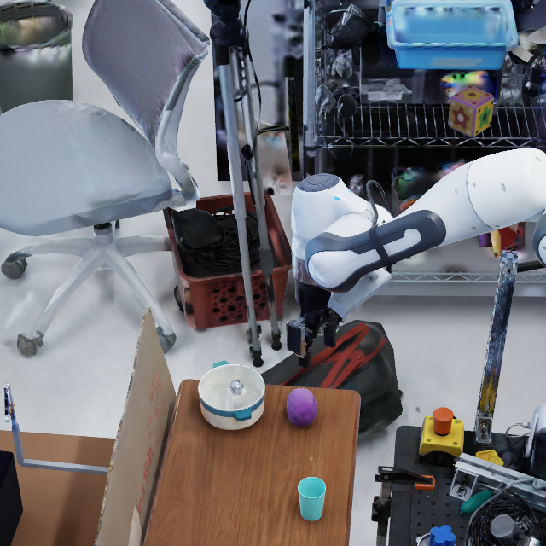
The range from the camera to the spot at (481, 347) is 13.0 ft.
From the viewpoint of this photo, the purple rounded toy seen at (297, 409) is 8.7 ft away.
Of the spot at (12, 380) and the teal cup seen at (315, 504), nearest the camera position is the teal cup seen at (315, 504).
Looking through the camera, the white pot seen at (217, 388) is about 9.0 ft away.
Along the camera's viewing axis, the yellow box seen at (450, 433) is 8.7 ft out.
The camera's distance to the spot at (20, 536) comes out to 8.6 ft.
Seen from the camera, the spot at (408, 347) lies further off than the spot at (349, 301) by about 5.2 ft.
